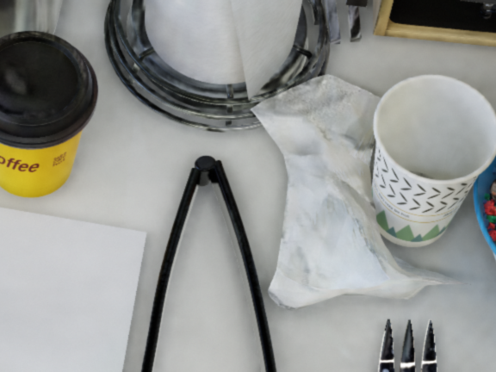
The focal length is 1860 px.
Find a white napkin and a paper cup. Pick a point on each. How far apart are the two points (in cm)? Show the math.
White napkin: at (311, 123), depth ≈ 137.3 cm
Paper cup: at (446, 140), depth ≈ 133.2 cm
Offset in the image plane ≈ 9.5 cm
Depth offset = 137.3 - 133.2 = 4.1 cm
Total distance = √(offset in the image plane² + depth offset²) = √(9.5² + 4.1²) = 10.3 cm
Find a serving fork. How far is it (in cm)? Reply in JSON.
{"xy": [385, 352], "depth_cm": 128.7}
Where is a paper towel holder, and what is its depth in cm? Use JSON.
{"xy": [235, 95], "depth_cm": 137.8}
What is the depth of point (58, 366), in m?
1.274
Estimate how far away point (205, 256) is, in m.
1.331
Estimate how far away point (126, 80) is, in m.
1.397
